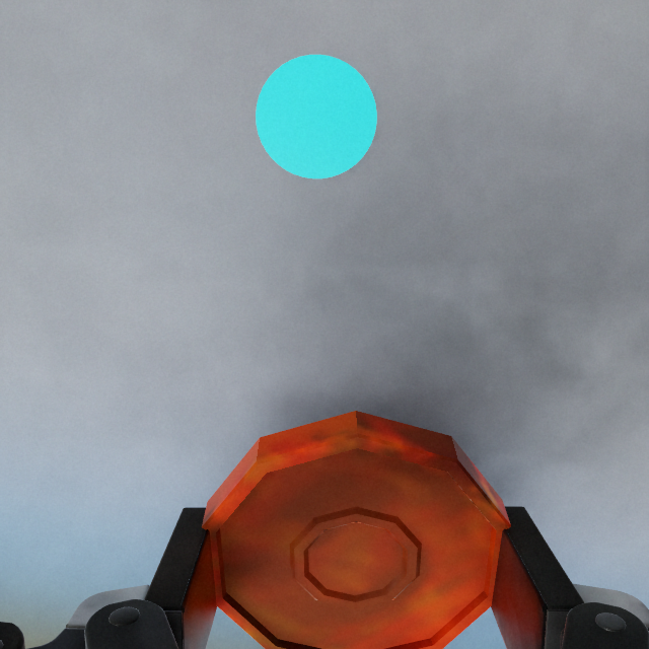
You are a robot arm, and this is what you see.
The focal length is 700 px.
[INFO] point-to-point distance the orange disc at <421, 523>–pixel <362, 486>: 1.5 cm.
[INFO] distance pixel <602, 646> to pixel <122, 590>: 7.7 cm.
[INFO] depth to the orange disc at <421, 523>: 13.9 cm.
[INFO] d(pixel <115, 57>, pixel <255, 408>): 8.2 cm.
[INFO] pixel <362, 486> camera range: 13.5 cm.
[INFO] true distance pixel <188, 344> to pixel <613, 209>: 9.6 cm.
